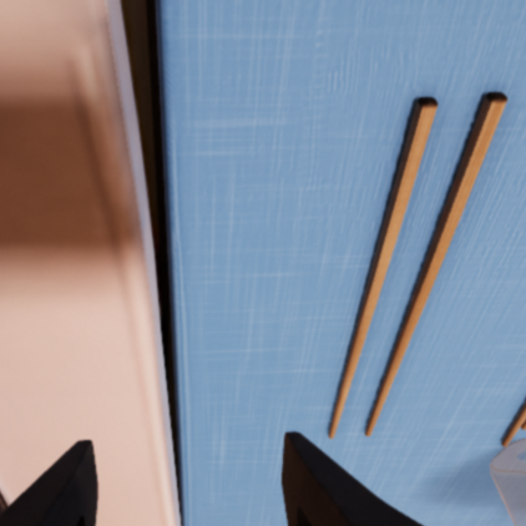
Going 6 cm along the direction the fingers point: short of the brown wooden chopstick at column 382, row 257 still?

Yes.

How far left or right of the fingertips is the brown wooden chopstick at column 382, row 257? Tell me briefly.

Just about 9.4 cm right.

Relative to where the hand is now, is the spot at pixel column 473, row 79 left or right? Answer in a sentence.

I'd say right.

Still short of the spot at pixel column 473, row 79 after the jaws advance 6 cm straight ahead?

Yes.

For the gripper to line up with the spot at pixel column 473, row 79, what vertical move in the tool frame is needed? Answer in a sentence.

The spot at pixel column 473, row 79 is 6.7 cm up.

